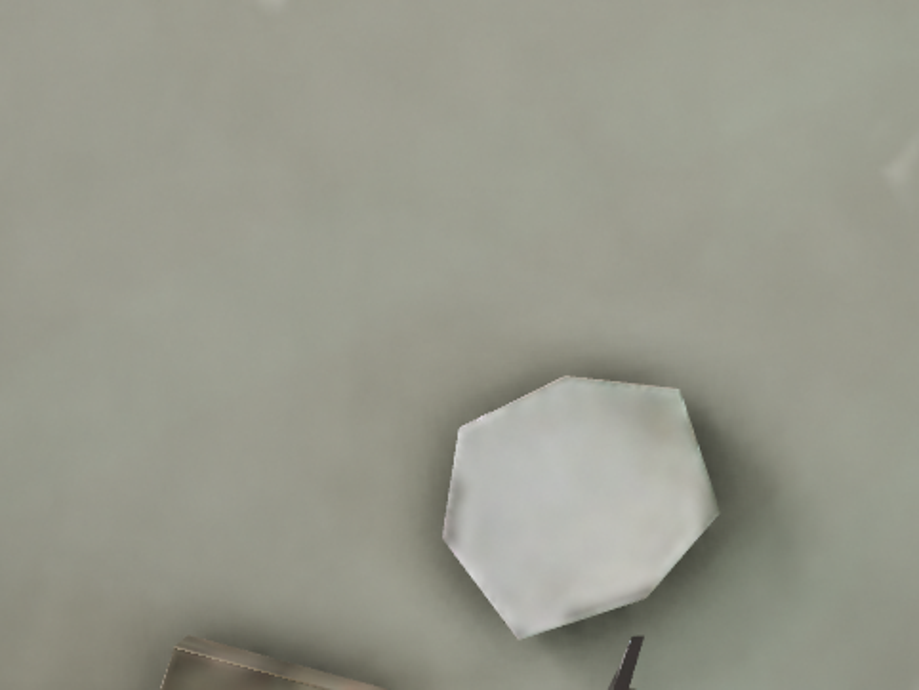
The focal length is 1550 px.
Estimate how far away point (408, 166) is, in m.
0.148
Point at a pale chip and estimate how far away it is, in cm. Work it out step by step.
Pixel: (567, 500)
Edge pixels: (444, 540), (701, 455)
Apparent size = √((701 − 444)² + (540 − 455)²) = 271 px
True size ≈ 2.4 cm
Distance from the camera = focal length × true size ÷ apparent size = 1550 × 2.4 ÷ 271 = 13.7 cm
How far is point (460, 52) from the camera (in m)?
0.150
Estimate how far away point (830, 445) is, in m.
0.142
